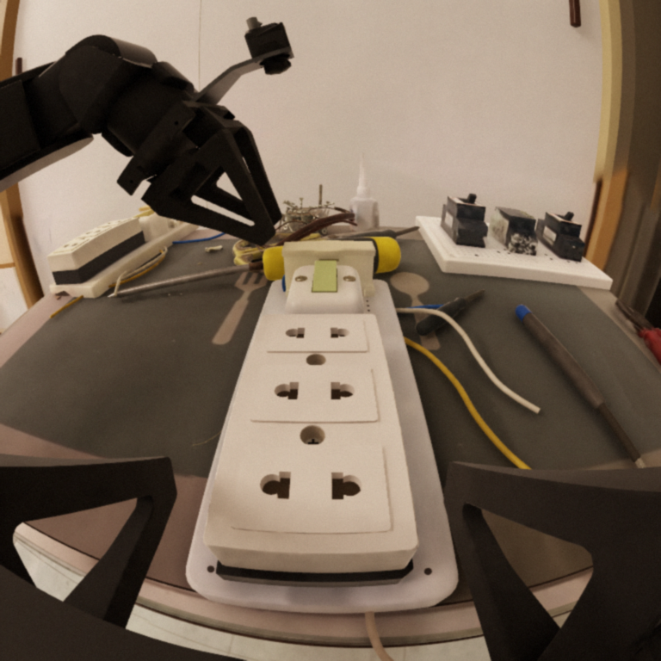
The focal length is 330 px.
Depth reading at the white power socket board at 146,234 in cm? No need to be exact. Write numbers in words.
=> Thirty-eight centimetres.
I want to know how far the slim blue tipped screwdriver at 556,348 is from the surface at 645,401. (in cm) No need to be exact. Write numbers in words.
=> Nine centimetres.
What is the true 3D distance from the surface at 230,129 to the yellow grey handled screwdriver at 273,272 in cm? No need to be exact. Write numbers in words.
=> Thirteen centimetres.
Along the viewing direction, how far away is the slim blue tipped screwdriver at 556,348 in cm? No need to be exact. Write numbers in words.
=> Twenty centimetres.
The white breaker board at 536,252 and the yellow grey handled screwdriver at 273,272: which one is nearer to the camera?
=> The yellow grey handled screwdriver.
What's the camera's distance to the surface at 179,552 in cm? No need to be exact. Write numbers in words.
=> Ten centimetres.
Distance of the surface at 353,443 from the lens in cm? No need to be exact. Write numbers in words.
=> Ten centimetres.
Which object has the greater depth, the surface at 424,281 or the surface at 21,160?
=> The surface at 424,281.
